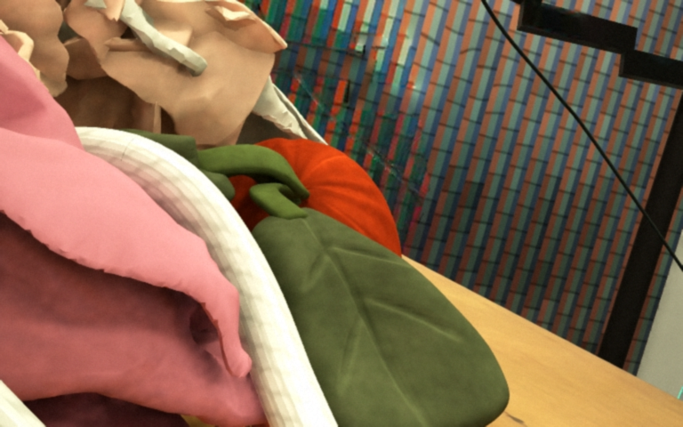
**Question:** Along the viewing direction, how far away is the spot at pixel (389, 379)?
A. 11.7 cm
B. 25.1 cm
C. 5.5 cm
D. 2.6 cm
**Answer:** B. 25.1 cm

**Question:** Find the distance between the spot at pixel (65, 144) and the camera.
A. 20.4 cm
B. 173.4 cm
C. 85.0 cm
D. 41.6 cm
**Answer:** A. 20.4 cm

**Question:** Which is nearer in depth, the spot at pixel (124, 279) or the spot at pixel (681, 300)?
A. the spot at pixel (681, 300)
B. the spot at pixel (124, 279)
**Answer:** B. the spot at pixel (124, 279)

**Question:** Is the spot at pixel (510, 325) set back farther from the camera than the spot at pixel (73, 83)?
A. No
B. Yes
**Answer:** B. Yes

**Question:** How far into the scene is the spot at pixel (643, 282), counting from the camera?
A. 82.3 cm
B. 119.5 cm
**Answer:** B. 119.5 cm

